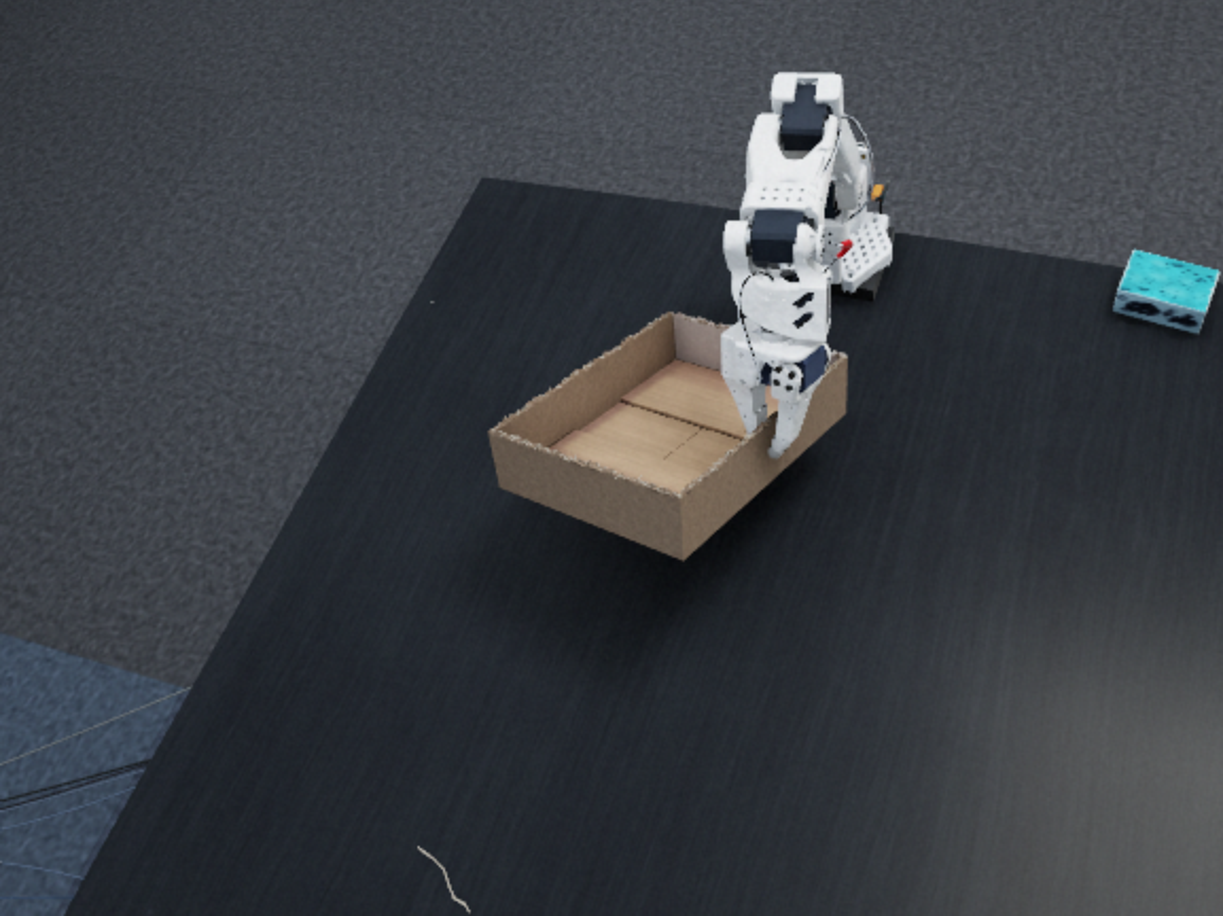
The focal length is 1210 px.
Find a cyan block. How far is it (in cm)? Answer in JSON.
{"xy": [1141, 289], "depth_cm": 101.4}
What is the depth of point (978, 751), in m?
0.841
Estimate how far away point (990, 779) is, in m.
0.829
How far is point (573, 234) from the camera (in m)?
1.185
